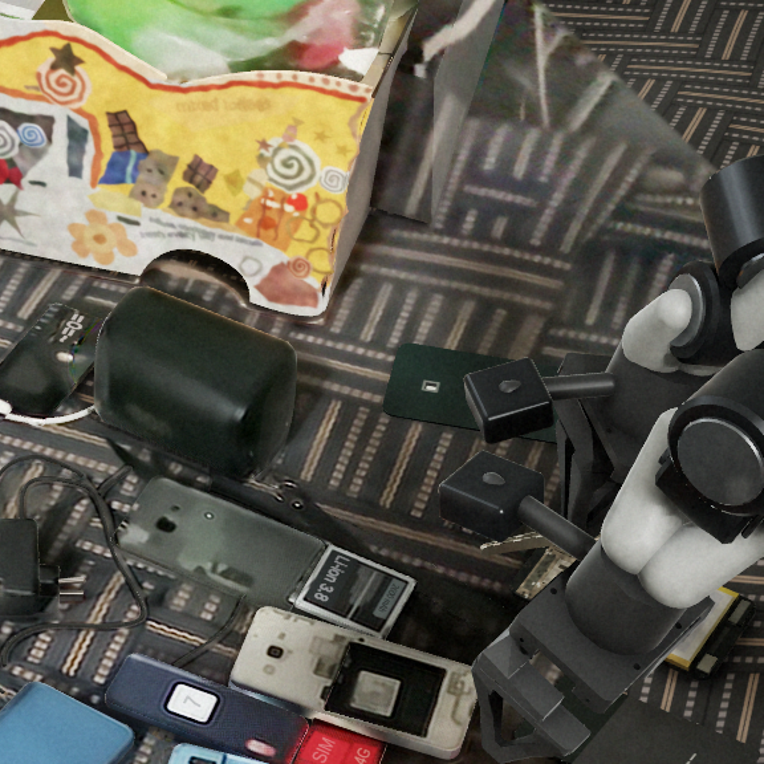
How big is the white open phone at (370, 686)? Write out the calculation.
True span ~ 14.4 cm
Endpoints: (241, 647), (470, 716)
Span in pixels = sqrt((470 - 241)**2 + (716 - 647)**2) = 239 px
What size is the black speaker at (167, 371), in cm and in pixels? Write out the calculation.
True span ~ 13.6 cm
Endpoints: (96, 343), (291, 421)
Span in pixels = sqrt((291 - 96)**2 + (421 - 343)**2) = 210 px
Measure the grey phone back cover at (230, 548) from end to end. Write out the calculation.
True span ~ 12.2 cm
Endpoints: (131, 507), (307, 581)
Span in pixels = sqrt((307 - 131)**2 + (581 - 507)**2) = 191 px
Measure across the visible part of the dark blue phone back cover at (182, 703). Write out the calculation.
True span ~ 11.7 cm
Endpoints: (115, 677), (298, 748)
Span in pixels = sqrt((298 - 115)**2 + (748 - 677)**2) = 196 px
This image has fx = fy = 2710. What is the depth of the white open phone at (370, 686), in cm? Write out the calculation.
Depth = focal length * true span / span in pixels = 2710 * 14.4 / 239 = 163.3 cm
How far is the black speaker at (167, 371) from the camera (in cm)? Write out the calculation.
Depth = focal length * true span / span in pixels = 2710 * 13.6 / 210 = 175.5 cm
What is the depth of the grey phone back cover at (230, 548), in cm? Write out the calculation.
Depth = focal length * true span / span in pixels = 2710 * 12.2 / 191 = 173.1 cm
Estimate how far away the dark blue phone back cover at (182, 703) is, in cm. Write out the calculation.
Depth = focal length * true span / span in pixels = 2710 * 11.7 / 196 = 161.8 cm
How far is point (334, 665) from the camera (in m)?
1.639
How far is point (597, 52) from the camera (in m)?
2.183
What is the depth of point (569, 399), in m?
1.608
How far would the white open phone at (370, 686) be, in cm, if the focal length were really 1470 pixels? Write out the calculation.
Depth = focal length * true span / span in pixels = 1470 * 14.4 / 239 = 88.6 cm
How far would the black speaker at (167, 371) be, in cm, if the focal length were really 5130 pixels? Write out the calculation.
Depth = focal length * true span / span in pixels = 5130 * 13.6 / 210 = 332.2 cm
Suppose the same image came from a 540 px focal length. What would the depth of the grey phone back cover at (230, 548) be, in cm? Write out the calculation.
Depth = focal length * true span / span in pixels = 540 * 12.2 / 191 = 34.5 cm
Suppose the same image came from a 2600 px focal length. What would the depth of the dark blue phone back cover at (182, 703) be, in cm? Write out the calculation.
Depth = focal length * true span / span in pixels = 2600 * 11.7 / 196 = 155.2 cm
